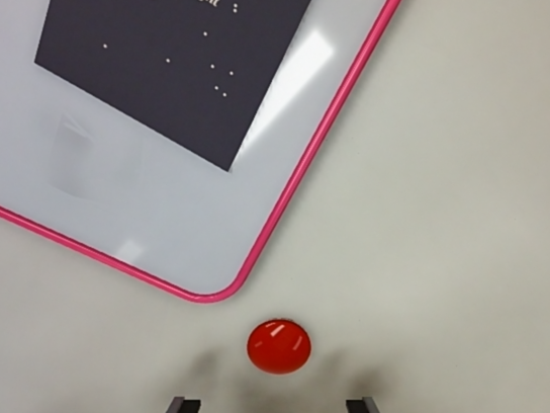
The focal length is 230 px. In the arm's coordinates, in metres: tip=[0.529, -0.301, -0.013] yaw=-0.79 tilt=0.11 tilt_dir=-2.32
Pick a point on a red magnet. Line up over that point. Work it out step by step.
Red magnet: pixel (273, 337)
Going straight down, the gripper lands at: (274, 360)
Error right in the picture ≈ 0.000 m
Error up in the picture ≈ 0.014 m
Picture right, in the arm's axes = (cos(yaw), sin(yaw)) = (cos(-0.79), sin(-0.79)) = (0.704, -0.710)
Picture up, in the arm's axes = (-sin(yaw), cos(yaw)) = (0.710, 0.704)
Move = error right × picture right + error up × picture up = 0.000 × (0.704, -0.710) + 0.014 × (0.710, 0.704) = (0.010, 0.010) m
Goal = tip + move = (0.529, -0.301) + (0.010, 0.010) = (0.539, -0.291) m
Length of the move = √(0.010² + 0.010²) = 0.014 m
Lined up already (within 0.02 m)? 0.014 < 0.02, so yes
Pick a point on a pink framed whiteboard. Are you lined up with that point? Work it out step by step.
Pink framed whiteboard: pixel (83, 153)
Going straight down, the gripper lands at: (274, 360)
Error right in the picture ≈ -0.089 m
Error up in the picture ≈ 0.118 m
Picture right, in the arm's axes = (cos(yaw), sin(yaw)) = (cos(-0.79), sin(-0.79)) = (0.704, -0.710)
Picture up, in the arm's axes = (-sin(yaw), cos(yaw)) = (0.710, 0.704)
Move = error right × picture right + error up × picture up = -0.089 × (0.704, -0.710) + 0.118 × (0.710, 0.704) = (0.021, 0.146) m
Goal = tip + move = (0.529, -0.301) + (0.021, 0.146) = (0.550, -0.155) m
Length of the move = √(0.021² + 0.146²) = 0.148 m
Lined up (within 0.02 m)? 0.148 ≥ 0.02, so no
